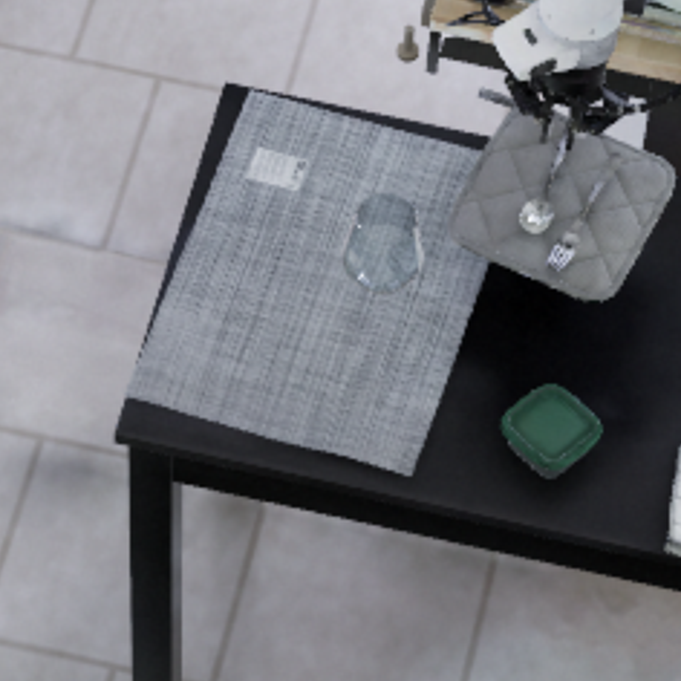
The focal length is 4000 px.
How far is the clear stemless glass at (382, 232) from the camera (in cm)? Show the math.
Real size ≈ 11.2 cm
Opposite edges: (382, 193), (382, 294)
Size in the image = 294 − 193 = 101 px
Distance = focal length × real size / size in the image = 4000 × 11.2 / 101 = 443.6 cm
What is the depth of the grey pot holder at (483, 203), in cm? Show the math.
Real size ≈ 20.9 cm
Opposite edges: (473, 164), (646, 238)
Size in the image = √((646 − 473)² + (238 − 164)²) = 188 px
Distance = focal length × real size / size in the image = 4000 × 20.9 / 188 = 444.7 cm
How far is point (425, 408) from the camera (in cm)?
437.6
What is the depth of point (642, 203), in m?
4.403
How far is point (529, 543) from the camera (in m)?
4.355
